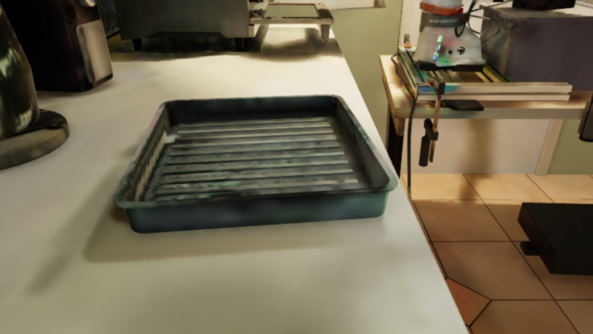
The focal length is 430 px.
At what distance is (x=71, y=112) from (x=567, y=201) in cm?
232.4

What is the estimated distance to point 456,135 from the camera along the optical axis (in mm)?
2344

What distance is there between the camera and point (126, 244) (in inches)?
13.70

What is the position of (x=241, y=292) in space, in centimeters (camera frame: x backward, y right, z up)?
(-29.8, -3.9, -8.8)

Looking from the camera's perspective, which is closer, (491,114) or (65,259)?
(65,259)

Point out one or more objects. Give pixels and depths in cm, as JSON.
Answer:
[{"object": "baking tray", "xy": [297, 149], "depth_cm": 50.7}, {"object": "toaster oven", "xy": [181, 10], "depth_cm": 96.8}]

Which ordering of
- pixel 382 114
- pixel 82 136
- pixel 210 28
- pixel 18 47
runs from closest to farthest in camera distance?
pixel 18 47
pixel 82 136
pixel 210 28
pixel 382 114

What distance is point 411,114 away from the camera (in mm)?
1100

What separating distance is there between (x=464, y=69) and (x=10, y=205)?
1.21m

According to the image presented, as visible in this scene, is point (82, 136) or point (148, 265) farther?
point (82, 136)

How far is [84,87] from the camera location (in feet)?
2.37

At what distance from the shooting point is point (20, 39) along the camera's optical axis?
689 millimetres

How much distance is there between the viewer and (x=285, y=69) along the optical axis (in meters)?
0.86

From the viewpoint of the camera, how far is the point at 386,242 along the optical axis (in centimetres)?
34.8

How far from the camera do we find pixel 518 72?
3.918ft

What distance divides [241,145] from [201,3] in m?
0.57

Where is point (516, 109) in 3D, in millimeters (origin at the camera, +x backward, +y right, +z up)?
(-1094, 565, 146)

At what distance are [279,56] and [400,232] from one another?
2.257 feet
